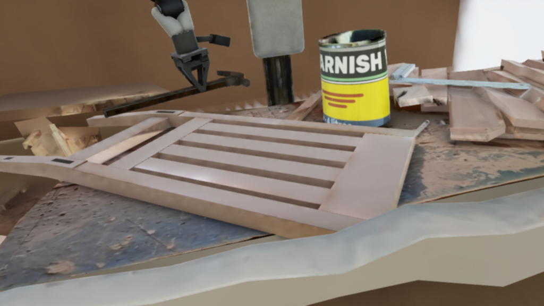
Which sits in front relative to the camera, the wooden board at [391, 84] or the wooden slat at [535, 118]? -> The wooden slat
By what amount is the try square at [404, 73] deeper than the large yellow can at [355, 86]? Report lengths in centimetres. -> 11.9 centimetres
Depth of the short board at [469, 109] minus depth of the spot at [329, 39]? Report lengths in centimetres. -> -14.1 centimetres
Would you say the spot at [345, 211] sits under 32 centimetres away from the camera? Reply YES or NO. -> NO
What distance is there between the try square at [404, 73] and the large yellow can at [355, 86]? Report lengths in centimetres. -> 20.7 centimetres
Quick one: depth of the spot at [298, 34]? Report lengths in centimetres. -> 105.9 centimetres
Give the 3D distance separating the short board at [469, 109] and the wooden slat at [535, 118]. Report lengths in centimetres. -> 11.4 centimetres
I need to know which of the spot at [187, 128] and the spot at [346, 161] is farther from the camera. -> The spot at [187, 128]
